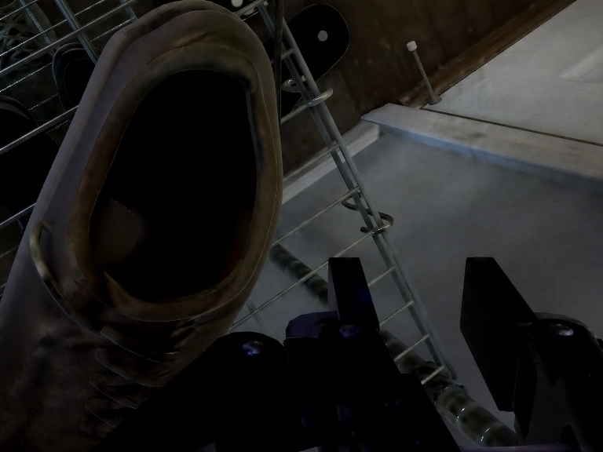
Does the gap between the lens and the wire shoe rack at x=458, y=410 exceed 30 centimeters?
yes
How much farther than the spot at x=115, y=140 is the spot at x=546, y=229 from the camera? Answer in a sentence.
The additional distance from the camera to the spot at x=546, y=229, beyond the spot at x=115, y=140, is 36.9 centimeters.
Camera-to-spot at x=191, y=329 range? Answer in a sentence.
The spot at x=191, y=329 is at a depth of 27.1 centimeters.
